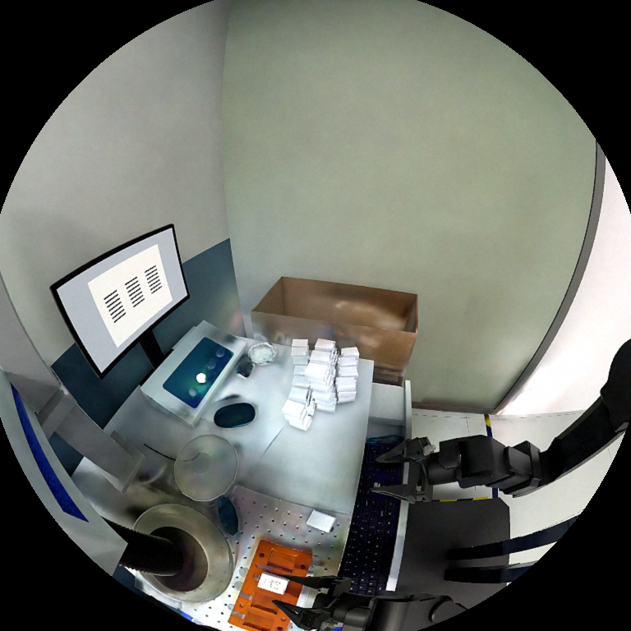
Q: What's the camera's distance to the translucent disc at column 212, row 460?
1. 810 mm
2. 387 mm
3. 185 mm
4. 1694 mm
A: 2. 387 mm
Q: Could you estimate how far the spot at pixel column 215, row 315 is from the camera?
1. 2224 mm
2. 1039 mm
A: 2. 1039 mm
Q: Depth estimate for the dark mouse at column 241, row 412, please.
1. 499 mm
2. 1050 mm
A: 1. 499 mm
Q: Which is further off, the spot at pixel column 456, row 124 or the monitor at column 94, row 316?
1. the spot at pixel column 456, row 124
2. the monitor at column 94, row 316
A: 1. the spot at pixel column 456, row 124
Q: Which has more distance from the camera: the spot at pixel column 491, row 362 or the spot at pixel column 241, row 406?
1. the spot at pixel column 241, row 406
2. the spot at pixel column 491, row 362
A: 2. the spot at pixel column 491, row 362
